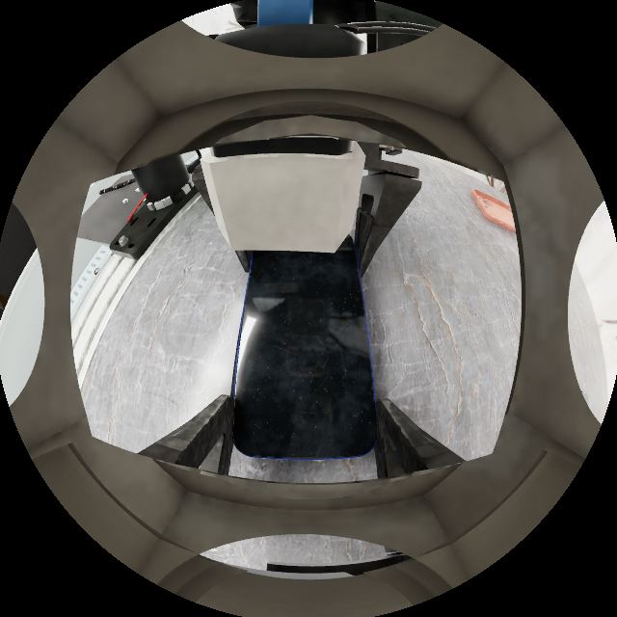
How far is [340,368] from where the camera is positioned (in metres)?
0.105

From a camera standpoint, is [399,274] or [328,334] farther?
[399,274]

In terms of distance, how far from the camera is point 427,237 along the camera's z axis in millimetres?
185

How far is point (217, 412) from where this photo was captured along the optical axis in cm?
7.7

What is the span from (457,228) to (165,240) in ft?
1.056

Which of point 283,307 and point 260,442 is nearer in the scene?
point 260,442

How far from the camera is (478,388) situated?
4.65 inches

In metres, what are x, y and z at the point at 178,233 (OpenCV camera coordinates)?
(-0.135, -0.078, 0.189)

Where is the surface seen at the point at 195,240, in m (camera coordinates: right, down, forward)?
(-0.109, -0.065, 0.183)

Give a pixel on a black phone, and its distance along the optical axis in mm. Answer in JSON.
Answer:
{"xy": [289, 304], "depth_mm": 124}

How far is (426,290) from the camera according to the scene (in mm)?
156

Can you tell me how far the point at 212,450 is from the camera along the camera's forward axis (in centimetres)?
7.8

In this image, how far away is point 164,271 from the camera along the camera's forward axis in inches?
6.54

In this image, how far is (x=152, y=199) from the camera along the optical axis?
18.3 centimetres

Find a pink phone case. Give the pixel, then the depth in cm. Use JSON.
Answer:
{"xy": [498, 210], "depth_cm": 22.8}

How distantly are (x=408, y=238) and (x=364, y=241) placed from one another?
8.6cm

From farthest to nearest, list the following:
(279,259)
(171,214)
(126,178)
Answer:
(126,178)
(171,214)
(279,259)

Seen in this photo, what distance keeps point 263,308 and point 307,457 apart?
0.270ft

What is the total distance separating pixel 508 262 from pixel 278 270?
10.37 inches
